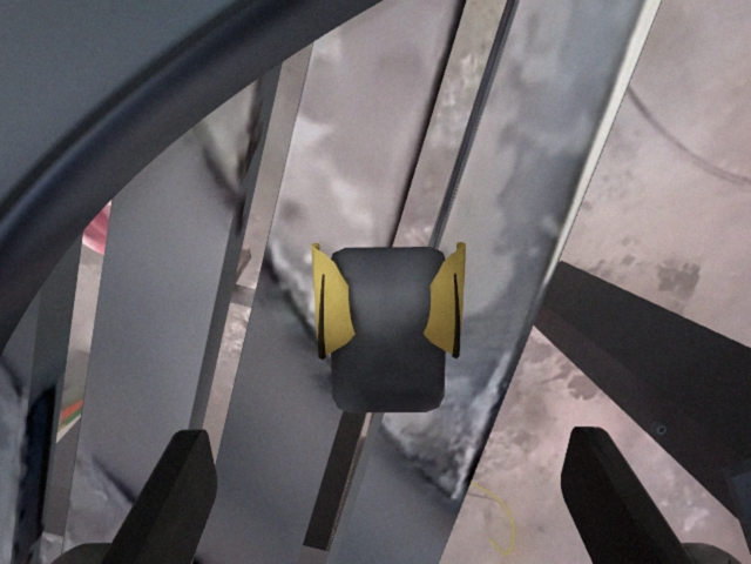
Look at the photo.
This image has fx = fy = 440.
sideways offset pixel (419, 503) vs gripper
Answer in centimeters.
1.9 centimeters right
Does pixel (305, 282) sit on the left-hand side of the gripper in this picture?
yes
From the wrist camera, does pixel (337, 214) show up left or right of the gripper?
left
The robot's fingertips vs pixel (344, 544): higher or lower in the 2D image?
higher
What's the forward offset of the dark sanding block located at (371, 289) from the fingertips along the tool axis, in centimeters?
about 6.8 centimeters
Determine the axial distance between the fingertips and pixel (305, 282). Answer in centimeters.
about 8.3 centimeters
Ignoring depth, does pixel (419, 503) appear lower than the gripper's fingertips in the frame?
yes
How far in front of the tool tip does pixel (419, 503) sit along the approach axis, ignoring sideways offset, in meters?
about 0.062 meters
